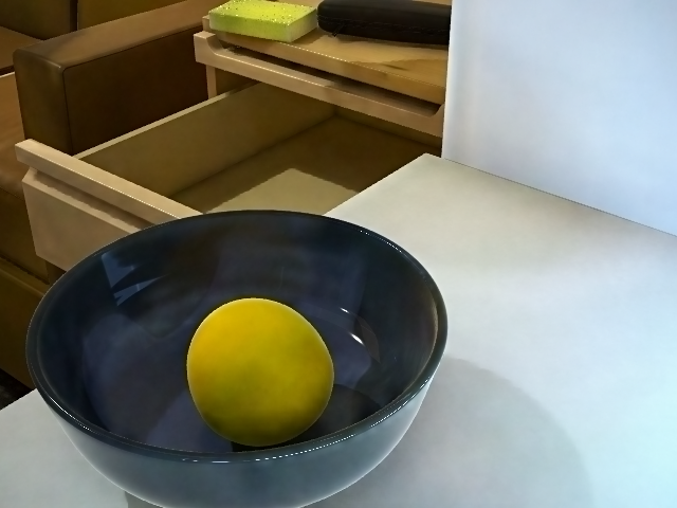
Question: does the yellow-green sponge located at x=285, y=23 exceed 190 cm in distance from the camera
Answer yes or no.
Answer: no

Question: Is the spot at pixel x=136, y=74 further away from the camera than the spot at pixel x=593, y=453? Answer yes or no.
Answer: yes

Question: please estimate depth for the spot at pixel x=261, y=365
Answer: Roughly 40.0 cm.

Question: What's the distance from my viewpoint to the spot at pixel x=614, y=158?
Answer: Its depth is about 62.6 cm.

Question: I'm trying to tell which is farther from the camera, the spot at pixel x=396, y=223 or the spot at pixel x=442, y=24.
Answer: It would be the spot at pixel x=442, y=24.

Question: I want to know how far the spot at pixel x=179, y=413 is from the camera.
Answer: That's 45.3 cm.

